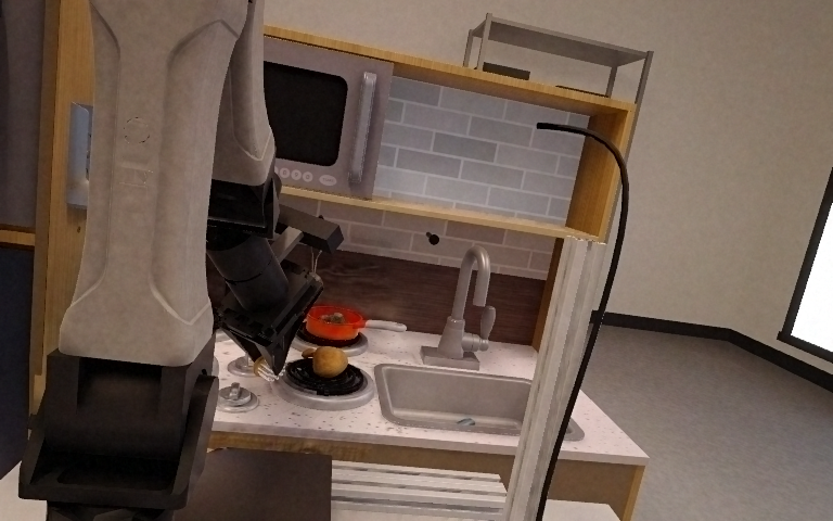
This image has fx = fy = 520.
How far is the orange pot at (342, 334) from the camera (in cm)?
81.8
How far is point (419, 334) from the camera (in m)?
0.968
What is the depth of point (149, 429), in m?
0.272
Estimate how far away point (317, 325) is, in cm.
80.3
